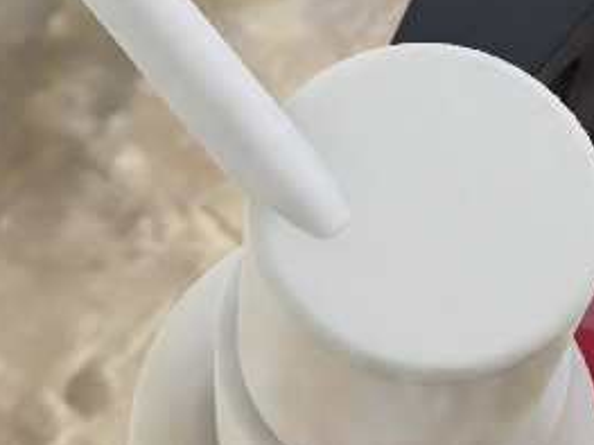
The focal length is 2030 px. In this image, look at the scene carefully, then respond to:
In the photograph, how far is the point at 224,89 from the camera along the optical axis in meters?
0.09

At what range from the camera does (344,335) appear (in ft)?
0.30

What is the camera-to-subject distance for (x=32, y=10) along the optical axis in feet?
1.10

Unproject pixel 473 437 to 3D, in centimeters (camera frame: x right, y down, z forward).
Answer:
(0.9, 1.1, 10.3)

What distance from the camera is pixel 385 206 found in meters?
0.09

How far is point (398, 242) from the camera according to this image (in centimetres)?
9.4

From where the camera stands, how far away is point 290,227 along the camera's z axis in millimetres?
94

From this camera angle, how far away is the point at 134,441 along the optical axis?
137 millimetres

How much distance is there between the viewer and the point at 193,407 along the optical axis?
132mm

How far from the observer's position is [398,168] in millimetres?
95
